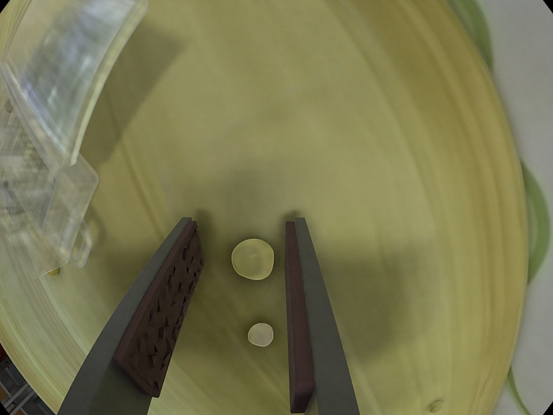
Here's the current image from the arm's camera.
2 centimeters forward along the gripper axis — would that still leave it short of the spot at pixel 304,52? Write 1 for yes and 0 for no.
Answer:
1
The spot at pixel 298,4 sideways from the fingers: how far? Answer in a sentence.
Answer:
The left/right gap between the gripper fingers and the spot at pixel 298,4 measures 2.2 centimeters right.
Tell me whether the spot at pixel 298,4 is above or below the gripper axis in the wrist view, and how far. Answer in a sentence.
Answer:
Relative to where the jaws point in the wrist view, the spot at pixel 298,4 is 9.7 centimeters up.
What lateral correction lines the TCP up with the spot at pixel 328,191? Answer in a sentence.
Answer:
With respect to the gripper tips, the lateral displacement of the spot at pixel 328,191 is 3.2 centimeters right.
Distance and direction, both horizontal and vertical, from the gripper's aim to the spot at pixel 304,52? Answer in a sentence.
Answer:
Relative to where the gripper currently aims, the spot at pixel 304,52 lies 2.4 centimeters right and 7.0 centimeters up.
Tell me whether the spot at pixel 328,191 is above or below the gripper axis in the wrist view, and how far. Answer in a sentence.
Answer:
Looking through the wrist camera, the vertical separation between the gripper's forward line and the spot at pixel 328,191 is 1.3 centimeters up.
